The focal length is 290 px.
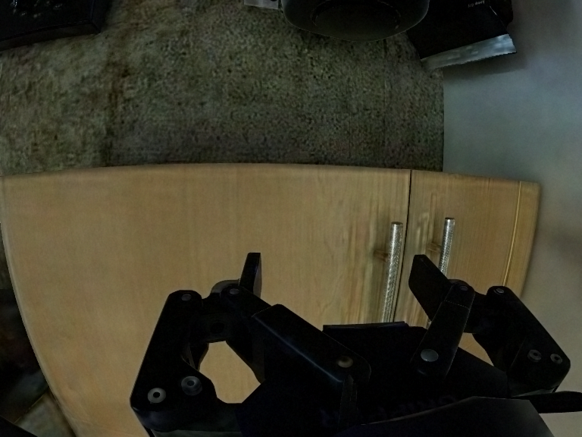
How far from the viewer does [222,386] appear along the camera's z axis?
0.26m

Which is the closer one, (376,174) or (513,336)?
(513,336)

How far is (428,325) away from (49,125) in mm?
679

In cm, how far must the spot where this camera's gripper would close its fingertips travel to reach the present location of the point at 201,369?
19.0

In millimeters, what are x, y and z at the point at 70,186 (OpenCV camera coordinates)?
(-176, -26, 185)

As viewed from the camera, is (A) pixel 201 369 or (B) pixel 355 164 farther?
(B) pixel 355 164

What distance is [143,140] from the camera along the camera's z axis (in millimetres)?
451

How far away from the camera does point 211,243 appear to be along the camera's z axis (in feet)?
0.77

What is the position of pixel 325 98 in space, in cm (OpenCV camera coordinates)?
(7.0, -24.4, 55.4)

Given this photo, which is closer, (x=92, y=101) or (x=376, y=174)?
(x=376, y=174)

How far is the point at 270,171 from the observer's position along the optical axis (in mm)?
242

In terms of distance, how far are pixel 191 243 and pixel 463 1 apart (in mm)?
654

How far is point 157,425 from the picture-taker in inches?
2.21

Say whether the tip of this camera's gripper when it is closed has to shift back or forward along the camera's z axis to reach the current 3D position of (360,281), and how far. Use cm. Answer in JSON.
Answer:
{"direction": "forward", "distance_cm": 12.7}

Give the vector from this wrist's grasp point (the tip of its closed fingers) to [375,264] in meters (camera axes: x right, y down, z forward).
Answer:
(0.063, 0.026, 0.130)

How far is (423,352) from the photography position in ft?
0.23

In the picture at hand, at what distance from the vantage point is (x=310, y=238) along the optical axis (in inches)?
10.48

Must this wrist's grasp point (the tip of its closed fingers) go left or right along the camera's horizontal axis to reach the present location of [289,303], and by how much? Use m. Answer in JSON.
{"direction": "left", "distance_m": 0.028}

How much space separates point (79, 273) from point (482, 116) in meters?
0.79

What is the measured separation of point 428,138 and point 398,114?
115 millimetres

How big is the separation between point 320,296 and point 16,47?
2.257ft

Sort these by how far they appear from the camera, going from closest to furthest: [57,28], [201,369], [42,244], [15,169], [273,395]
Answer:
[273,395]
[42,244]
[201,369]
[57,28]
[15,169]

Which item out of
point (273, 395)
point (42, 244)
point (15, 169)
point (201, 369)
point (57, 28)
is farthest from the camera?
point (15, 169)

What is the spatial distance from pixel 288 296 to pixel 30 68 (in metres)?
0.60

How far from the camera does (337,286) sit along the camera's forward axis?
28.7cm

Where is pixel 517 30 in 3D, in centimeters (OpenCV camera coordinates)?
(50.7, -41.9, 41.1)

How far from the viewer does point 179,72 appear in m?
0.45
